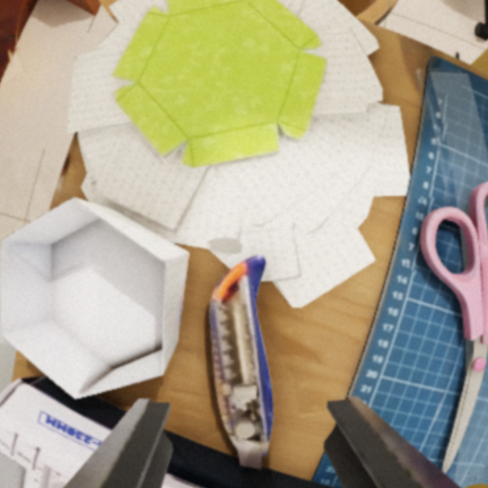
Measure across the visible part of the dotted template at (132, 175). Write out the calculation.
Physical size ≈ 4.2 cm
Edge pixels: (119, 204), (148, 142)
Size in the image = √((148 − 119)² + (204 − 142)²) = 68 px
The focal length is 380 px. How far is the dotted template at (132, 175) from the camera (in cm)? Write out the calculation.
Distance from the camera = focal length × physical size ÷ size in the image = 380 × 4.2 ÷ 68 = 23.5 cm
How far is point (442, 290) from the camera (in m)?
0.205
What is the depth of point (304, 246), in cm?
21.4
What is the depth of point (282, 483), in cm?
19.5
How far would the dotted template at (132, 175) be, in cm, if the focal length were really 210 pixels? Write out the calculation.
Distance from the camera = focal length × physical size ÷ size in the image = 210 × 4.2 ÷ 68 = 13.0 cm
